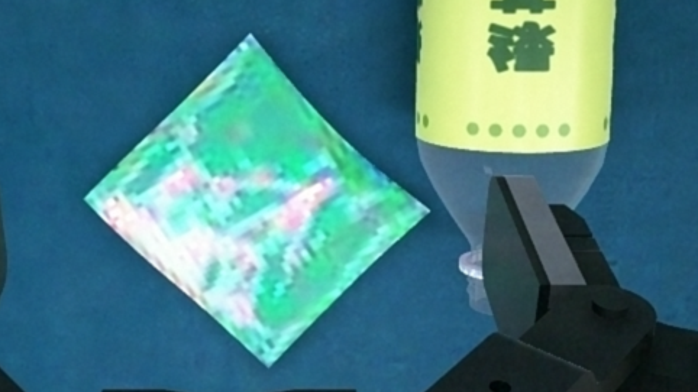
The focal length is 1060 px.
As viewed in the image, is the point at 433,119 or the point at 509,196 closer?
the point at 509,196

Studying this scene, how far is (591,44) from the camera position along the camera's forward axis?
13.63 inches

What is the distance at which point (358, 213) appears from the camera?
41.4cm

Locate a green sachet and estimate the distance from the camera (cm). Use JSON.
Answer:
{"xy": [188, 194], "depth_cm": 40.7}

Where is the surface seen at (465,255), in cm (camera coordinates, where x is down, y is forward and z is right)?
(2.2, 39.6, 4.3)

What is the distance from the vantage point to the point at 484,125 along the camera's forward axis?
1.140ft

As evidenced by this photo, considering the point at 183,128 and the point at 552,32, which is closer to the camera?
the point at 552,32

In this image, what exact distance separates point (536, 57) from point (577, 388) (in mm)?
229

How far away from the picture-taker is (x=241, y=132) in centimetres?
40.3

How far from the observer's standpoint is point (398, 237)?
1.365 feet

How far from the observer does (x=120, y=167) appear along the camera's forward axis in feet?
1.32

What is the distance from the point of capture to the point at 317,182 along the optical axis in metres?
0.41

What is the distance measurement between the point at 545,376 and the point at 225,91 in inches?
11.51

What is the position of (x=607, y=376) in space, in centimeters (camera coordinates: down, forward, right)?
(2.2, 13.2, 3.1)

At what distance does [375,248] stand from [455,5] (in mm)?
112

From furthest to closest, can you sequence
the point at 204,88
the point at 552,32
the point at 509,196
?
the point at 204,88 > the point at 552,32 > the point at 509,196

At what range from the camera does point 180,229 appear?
0.41 meters

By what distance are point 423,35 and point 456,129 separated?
35 millimetres
